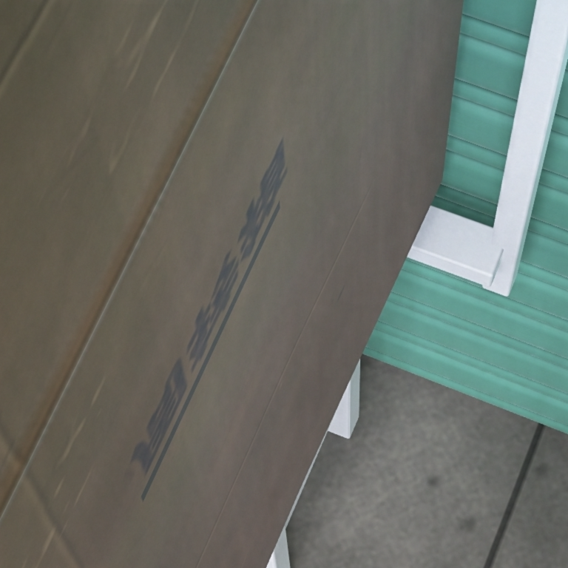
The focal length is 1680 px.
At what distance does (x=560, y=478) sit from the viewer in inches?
59.50

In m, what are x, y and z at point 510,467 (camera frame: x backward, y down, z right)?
(-1.517, 0.166, 0.204)

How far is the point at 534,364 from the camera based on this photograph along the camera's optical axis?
1.404 metres

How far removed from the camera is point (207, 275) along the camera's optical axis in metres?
0.615

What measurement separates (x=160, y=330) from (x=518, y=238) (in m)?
0.562

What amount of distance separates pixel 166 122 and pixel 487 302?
870 millimetres

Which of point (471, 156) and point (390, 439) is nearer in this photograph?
point (471, 156)

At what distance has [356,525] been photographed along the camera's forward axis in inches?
59.07

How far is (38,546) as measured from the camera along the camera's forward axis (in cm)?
52.8

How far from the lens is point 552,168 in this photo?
1097 mm

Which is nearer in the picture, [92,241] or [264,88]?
[92,241]

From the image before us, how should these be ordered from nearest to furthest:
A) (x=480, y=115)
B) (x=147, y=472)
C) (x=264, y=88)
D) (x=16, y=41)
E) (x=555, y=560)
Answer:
1. (x=16, y=41)
2. (x=264, y=88)
3. (x=147, y=472)
4. (x=480, y=115)
5. (x=555, y=560)

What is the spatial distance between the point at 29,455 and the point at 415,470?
1.063m

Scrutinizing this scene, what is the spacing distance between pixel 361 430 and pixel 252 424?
2.388 feet

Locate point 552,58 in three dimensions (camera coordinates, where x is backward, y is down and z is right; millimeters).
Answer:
(-895, -120, 143)

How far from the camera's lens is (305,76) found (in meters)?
0.648

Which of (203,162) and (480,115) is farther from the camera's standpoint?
(480,115)

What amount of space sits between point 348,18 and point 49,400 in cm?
26.1

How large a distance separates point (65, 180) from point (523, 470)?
44.72 inches

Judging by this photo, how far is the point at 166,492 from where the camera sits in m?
0.683

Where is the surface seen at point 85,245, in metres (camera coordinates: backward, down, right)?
(-0.465, -0.011, -0.055)

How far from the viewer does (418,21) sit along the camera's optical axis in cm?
83.3

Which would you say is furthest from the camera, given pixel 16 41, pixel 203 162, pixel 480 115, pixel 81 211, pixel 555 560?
pixel 555 560
